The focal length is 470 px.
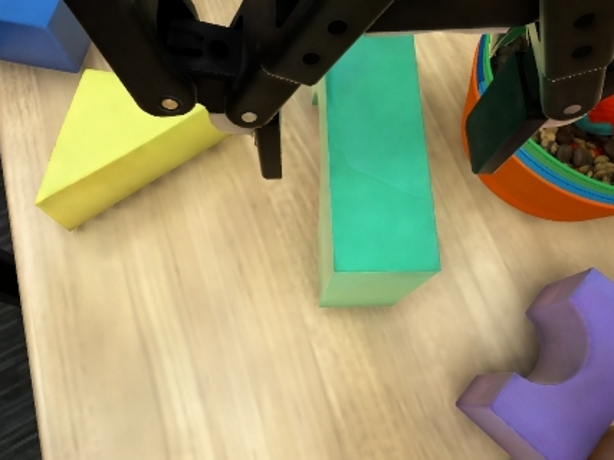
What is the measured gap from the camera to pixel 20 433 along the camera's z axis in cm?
109.6

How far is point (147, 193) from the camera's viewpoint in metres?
0.245

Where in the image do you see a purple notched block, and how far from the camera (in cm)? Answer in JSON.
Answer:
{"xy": [591, 344], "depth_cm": 19.1}

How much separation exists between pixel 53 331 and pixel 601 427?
238 mm

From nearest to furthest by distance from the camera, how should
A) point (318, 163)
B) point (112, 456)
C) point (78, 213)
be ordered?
point (112, 456), point (78, 213), point (318, 163)

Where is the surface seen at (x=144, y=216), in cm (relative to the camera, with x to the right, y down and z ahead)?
(-8.5, -0.7, 24.1)

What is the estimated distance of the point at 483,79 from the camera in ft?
0.675

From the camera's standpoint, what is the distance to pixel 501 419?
18.1cm

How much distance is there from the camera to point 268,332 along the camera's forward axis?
225 millimetres

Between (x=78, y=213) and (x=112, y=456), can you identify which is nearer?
(x=112, y=456)

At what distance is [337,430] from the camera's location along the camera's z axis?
212 mm

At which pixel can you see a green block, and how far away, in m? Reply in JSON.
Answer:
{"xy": [373, 135], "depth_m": 0.174}

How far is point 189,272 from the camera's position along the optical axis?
0.763 ft

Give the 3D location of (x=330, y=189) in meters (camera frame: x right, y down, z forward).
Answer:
(0.008, -0.015, 0.167)

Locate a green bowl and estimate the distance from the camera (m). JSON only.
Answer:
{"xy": [538, 151], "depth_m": 0.189}

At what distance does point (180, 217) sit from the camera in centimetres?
24.1

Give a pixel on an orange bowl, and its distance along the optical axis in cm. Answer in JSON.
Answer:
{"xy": [535, 197], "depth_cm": 21.9}

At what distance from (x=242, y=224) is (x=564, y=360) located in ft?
0.521

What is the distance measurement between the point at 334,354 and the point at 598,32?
0.561 ft

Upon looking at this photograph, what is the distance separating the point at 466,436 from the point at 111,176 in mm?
204
